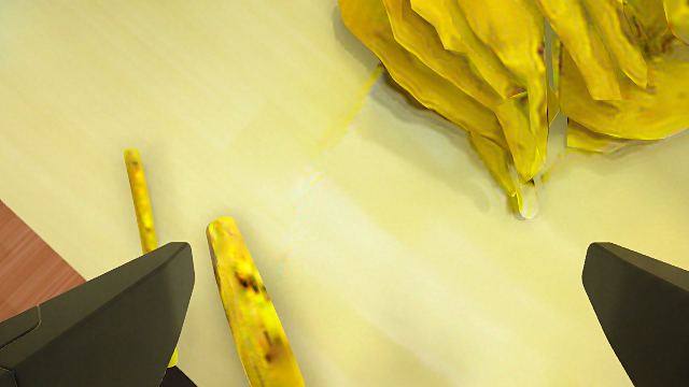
The distance from the camera to the spot at <470, 71> is 208 mm.
Depth comparison of the spot at <44, 329> and the spot at <501, 26>: the farther is the spot at <501, 26>.
Comparing the spot at <139, 382> and the spot at <443, 86>, the more distant object is the spot at <443, 86>.
